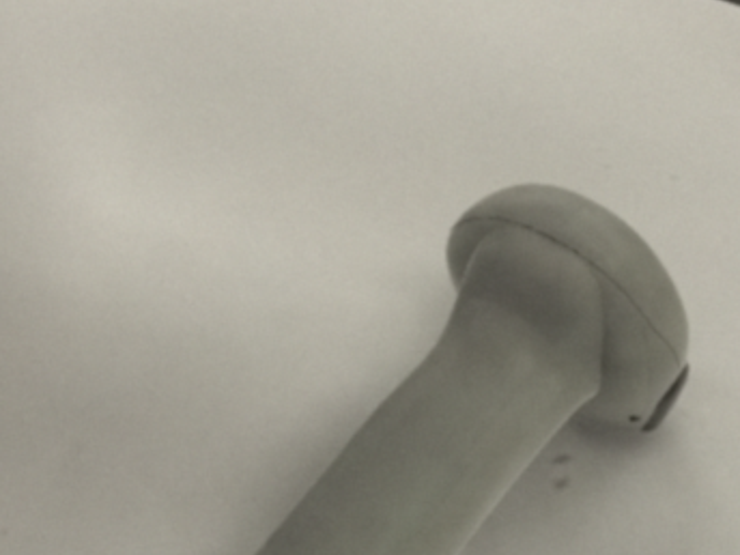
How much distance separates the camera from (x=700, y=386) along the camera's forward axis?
0.218 metres

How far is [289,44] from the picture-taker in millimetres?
383

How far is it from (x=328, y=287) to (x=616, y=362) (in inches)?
4.96

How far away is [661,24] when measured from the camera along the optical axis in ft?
1.365

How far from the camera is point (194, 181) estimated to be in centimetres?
30.2

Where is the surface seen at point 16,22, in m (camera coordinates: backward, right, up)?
(-0.389, -0.142, 0.107)

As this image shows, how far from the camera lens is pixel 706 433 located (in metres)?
0.204

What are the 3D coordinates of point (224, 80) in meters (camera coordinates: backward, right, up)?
(-0.357, -0.053, 0.083)

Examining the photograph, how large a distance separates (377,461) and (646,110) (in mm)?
277

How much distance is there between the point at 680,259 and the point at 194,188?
0.609 ft

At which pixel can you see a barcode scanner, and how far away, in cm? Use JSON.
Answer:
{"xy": [383, 525], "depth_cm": 12.8}

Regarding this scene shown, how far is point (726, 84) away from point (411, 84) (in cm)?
16.8

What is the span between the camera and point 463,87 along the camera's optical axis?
1.174 feet

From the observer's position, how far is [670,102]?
352mm

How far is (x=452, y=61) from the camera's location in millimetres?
376
